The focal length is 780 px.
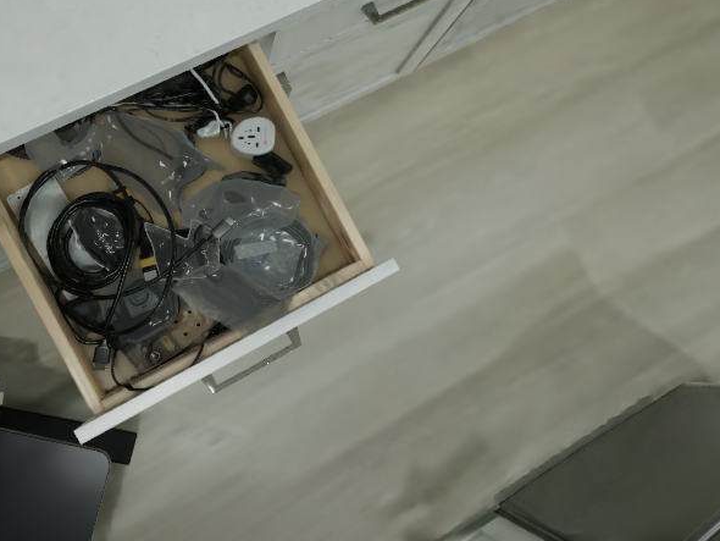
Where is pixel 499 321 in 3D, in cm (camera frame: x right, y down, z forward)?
(35.8, 13.1, 199.2)

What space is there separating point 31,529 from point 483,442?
1202 mm

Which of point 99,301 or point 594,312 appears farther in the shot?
point 594,312

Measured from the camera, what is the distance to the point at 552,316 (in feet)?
6.638

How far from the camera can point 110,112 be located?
3.426ft

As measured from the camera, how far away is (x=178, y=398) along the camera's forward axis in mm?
1809

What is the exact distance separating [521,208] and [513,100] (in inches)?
11.31

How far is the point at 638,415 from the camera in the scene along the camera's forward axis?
187.8 cm

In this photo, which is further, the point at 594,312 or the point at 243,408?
the point at 594,312

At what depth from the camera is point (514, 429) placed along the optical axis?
1975mm

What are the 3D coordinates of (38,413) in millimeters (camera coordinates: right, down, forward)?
(-689, 306, 1665)

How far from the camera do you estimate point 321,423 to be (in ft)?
6.147

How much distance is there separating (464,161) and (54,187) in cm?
118.8

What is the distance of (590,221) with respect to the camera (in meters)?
2.070

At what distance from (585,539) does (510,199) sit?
89.8 centimetres

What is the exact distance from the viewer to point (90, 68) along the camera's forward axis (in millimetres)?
908

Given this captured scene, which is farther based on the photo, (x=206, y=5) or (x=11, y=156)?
(x=11, y=156)
